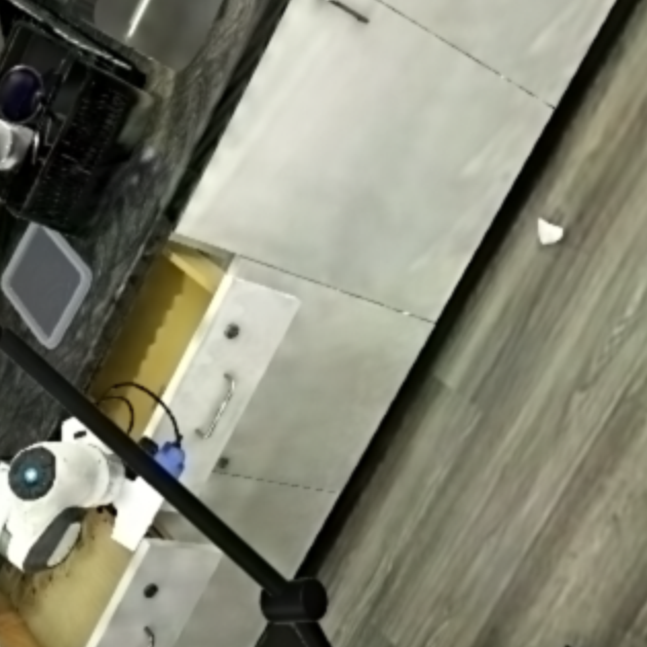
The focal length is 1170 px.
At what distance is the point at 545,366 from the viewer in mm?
2321

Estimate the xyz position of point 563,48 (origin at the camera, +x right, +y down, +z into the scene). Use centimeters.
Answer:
(44.0, -51.3, 222.3)

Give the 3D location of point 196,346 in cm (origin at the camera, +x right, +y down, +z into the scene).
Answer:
(-19.3, 3.4, 175.0)

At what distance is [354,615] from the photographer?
249.0 centimetres

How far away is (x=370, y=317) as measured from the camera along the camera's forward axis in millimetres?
2236

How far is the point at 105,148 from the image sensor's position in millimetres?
1816

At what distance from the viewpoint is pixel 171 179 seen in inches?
70.39

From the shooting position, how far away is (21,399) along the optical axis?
1.928 metres

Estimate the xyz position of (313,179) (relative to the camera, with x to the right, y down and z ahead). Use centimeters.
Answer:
(-2.0, -24.4, 197.6)

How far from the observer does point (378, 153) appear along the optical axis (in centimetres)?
204.5

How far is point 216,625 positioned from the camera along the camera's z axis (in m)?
2.385

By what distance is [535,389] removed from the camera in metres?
2.326
